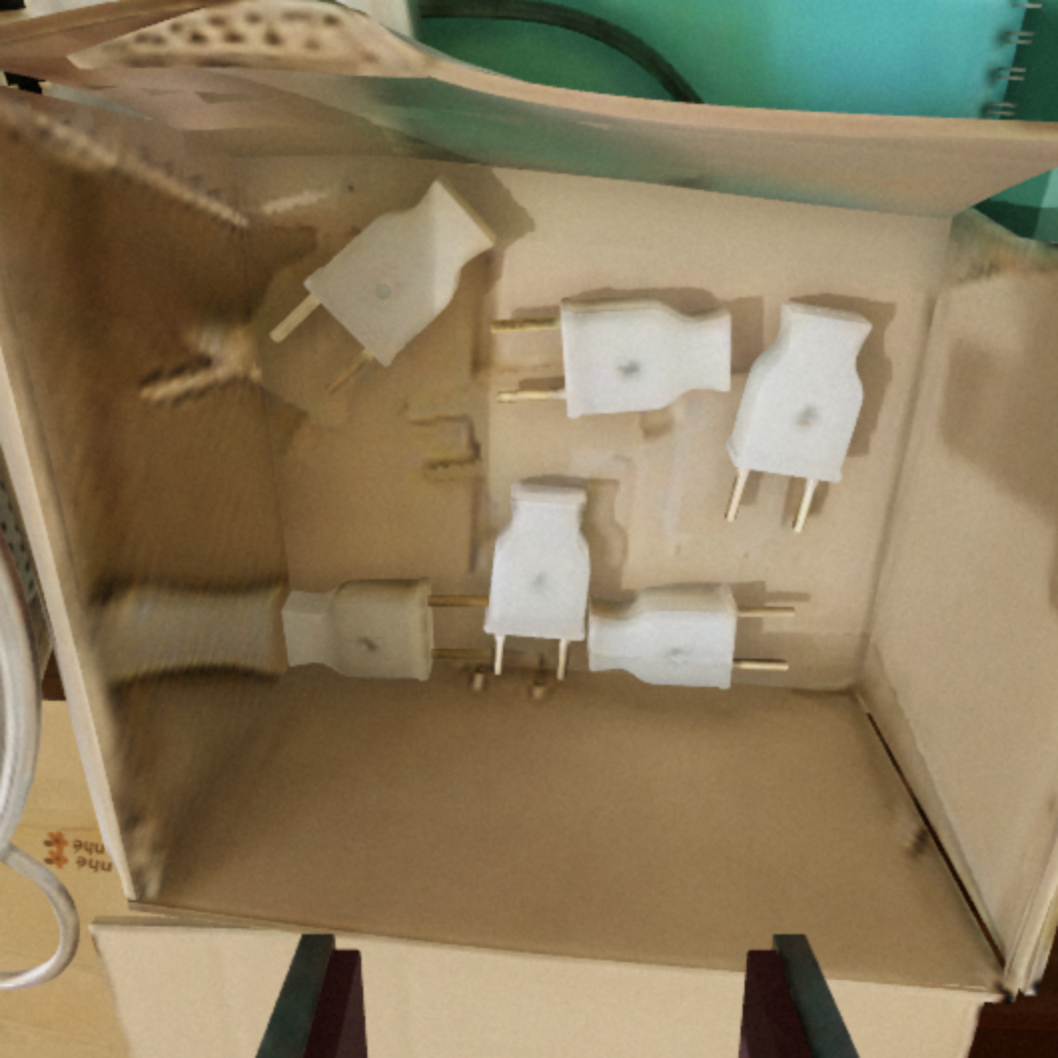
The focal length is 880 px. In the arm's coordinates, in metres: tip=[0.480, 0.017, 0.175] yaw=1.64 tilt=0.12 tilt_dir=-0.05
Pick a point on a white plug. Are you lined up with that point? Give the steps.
White plug: at (543, 605)
Going straight down, the gripper lands at: (548, 449)
Error right in the image ≈ -0.001 m
Error up in the image ≈ -0.042 m
Image right, in the arm's axes = (cos(yaw), sin(yaw)) = (cos(1.64), sin(1.64)) = (-0.069, 0.998)
Image up, in the arm's axes = (-sin(yaw), cos(yaw)) = (-0.998, -0.069)
Move = error right × image right + error up × image up = -0.001 × (-0.069, 0.998) + (-0.042) × (-0.998, -0.069) = (0.042, 0.002) m
Target = tip + move = (0.480, 0.017) + (0.042, 0.002) = (0.522, 0.019) m
Length of the move = √(0.042² + 0.002²) = 0.042 m
Lined up (within 0.02 m)? 0.042 ≥ 0.02, so no
